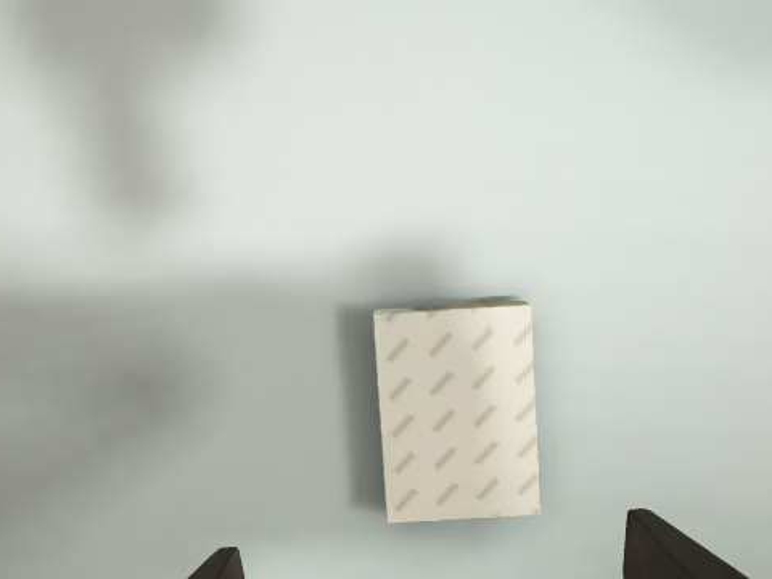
In this image, how far are the gripper's fingertips from pixel <425, 335>?
A) 6.1 centimetres
B) 3.0 centimetres
A) 6.1 centimetres
What is the lateral distance, with direction, from the gripper tips to pixel <449, 420>?
right: 0.7 centimetres
How far left or right should I steer the arm to line up with pixel <398, 309>?
left: 0.5 centimetres
